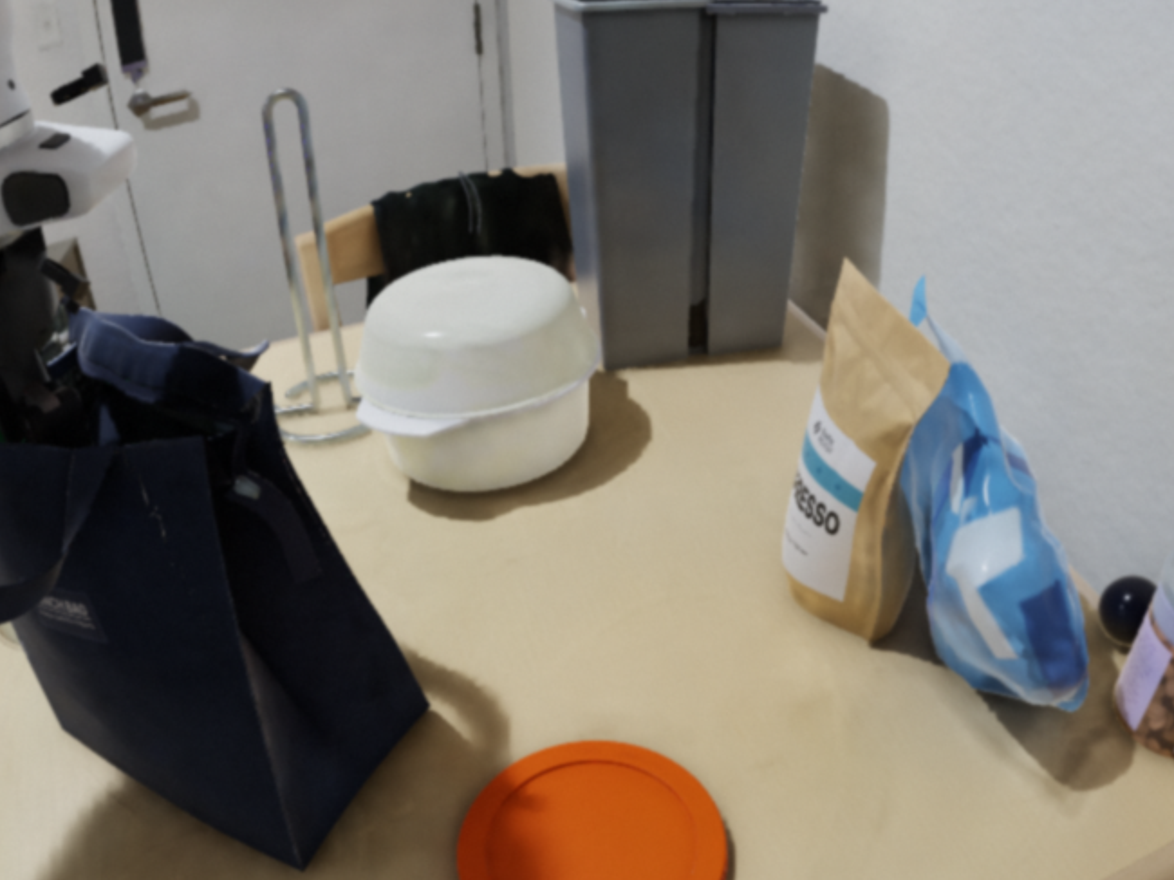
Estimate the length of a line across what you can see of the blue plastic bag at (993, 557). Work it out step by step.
Physical size ≈ 21.2 cm
Opposite edges: (948, 334), (1022, 700)
Size in pixels = √((1022 − 948)² + (700 − 334)²) = 373 px
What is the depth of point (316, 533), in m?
0.44
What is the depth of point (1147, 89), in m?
0.51
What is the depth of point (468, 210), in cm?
105.5
